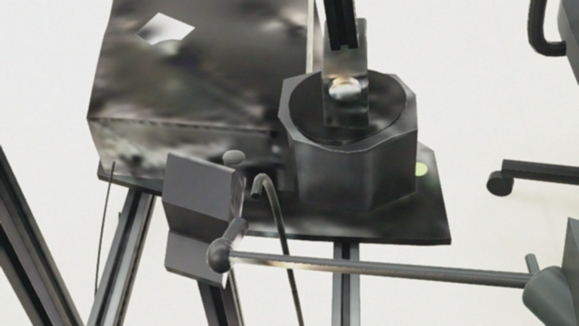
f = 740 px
Can you see whether the spot at (505, 187) or the spot at (302, 139) is farther from the camera?
the spot at (505, 187)
How far back from the lens is the spot at (369, 170)? (Unit: inches) No need to be exact. Say it as you would aloud.
twenty-one inches
Depth reading at the spot at (528, 33)? (Unit: inches) No need to be exact. Say it as you would aloud.
forty-nine inches
Which is the closer of the two, the spot at (512, 181) or the spot at (253, 222)?
the spot at (253, 222)
dist the spot at (253, 222) to the spot at (505, 187)? (Unit: inches) No need to be exact. Say it as you would aloud.
forty-five inches
